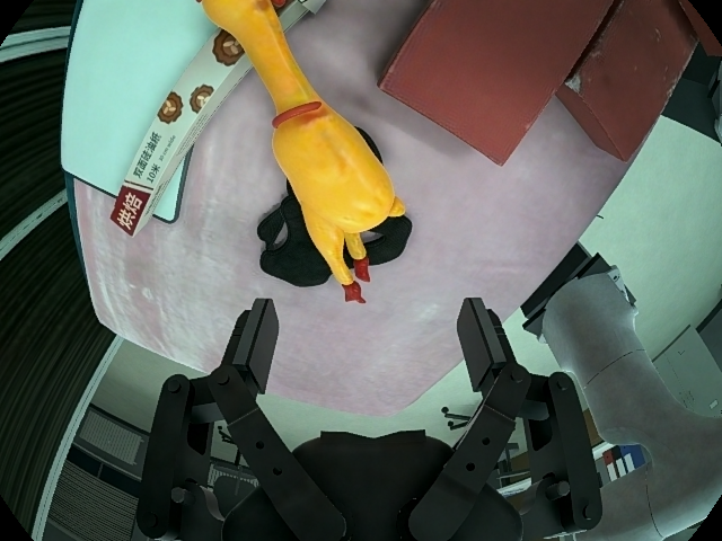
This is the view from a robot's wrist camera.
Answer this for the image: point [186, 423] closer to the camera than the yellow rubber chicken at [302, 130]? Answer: Yes
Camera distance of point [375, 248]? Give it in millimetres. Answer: ~318 millimetres
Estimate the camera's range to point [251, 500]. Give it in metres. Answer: ~0.058 metres
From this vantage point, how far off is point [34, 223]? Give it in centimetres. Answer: ~42.2 centimetres
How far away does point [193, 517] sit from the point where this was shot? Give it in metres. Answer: ~0.054 metres
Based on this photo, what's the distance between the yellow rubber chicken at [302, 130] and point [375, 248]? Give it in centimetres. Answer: ~16.2 centimetres
